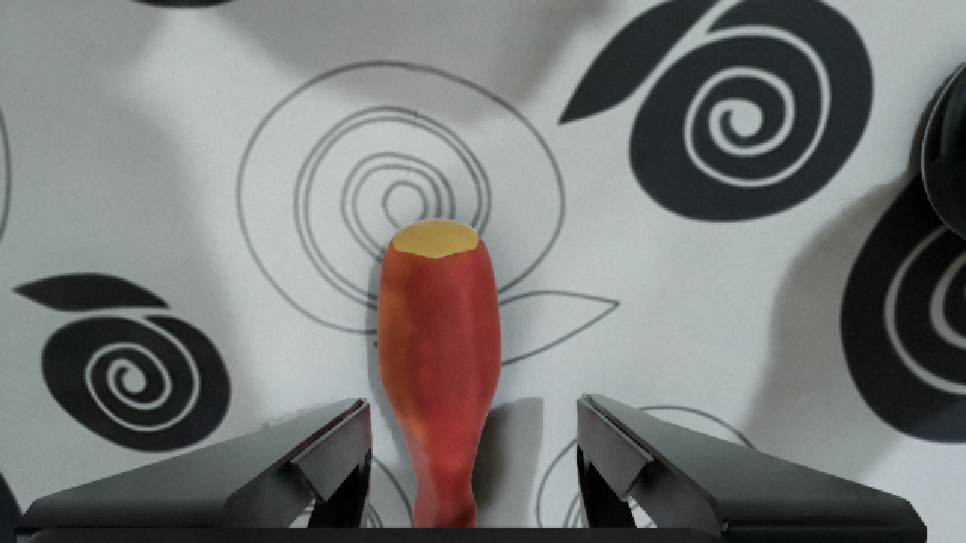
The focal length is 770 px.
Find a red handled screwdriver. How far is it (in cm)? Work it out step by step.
Position in the image: (450, 400)
Edges: (379, 373), (499, 373)
Apparent size = 499 − 379 = 120 px
Real size ≈ 2.5 cm
Distance from the camera = focal length × real size / apparent size = 770 × 2.5 / 120 = 16.0 cm
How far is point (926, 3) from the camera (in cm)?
15.8
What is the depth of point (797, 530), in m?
0.076
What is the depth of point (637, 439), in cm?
10.9
